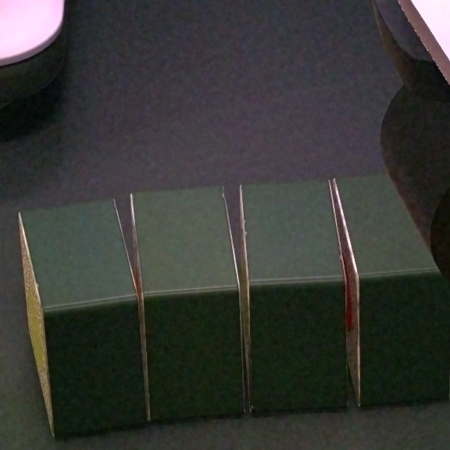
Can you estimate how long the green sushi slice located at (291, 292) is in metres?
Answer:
about 0.052m
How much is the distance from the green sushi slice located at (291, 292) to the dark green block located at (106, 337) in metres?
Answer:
about 0.041m
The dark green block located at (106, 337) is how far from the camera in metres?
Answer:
about 0.541m
